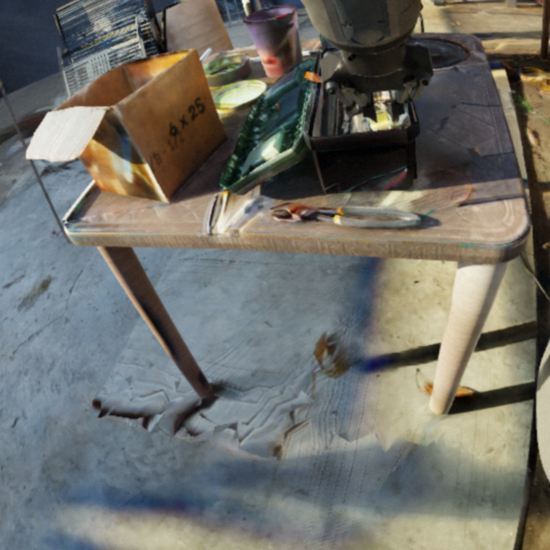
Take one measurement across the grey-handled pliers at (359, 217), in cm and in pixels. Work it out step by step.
Actual size ≈ 16.9 cm
Edges: (289, 214), (420, 220)
Apparent size = sqrt((420 - 289)^2 + (220 - 214)^2) = 131 px
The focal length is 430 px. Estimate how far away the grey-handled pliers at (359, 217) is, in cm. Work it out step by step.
Depth = focal length * actual size / apparent size = 430 * 16.9 / 131 = 55.5 cm
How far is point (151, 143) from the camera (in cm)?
58.2
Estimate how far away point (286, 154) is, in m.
0.514
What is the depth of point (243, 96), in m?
0.841
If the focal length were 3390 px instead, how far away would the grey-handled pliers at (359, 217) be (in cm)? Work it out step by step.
Depth = focal length * actual size / apparent size = 3390 * 16.9 / 131 = 437.3 cm
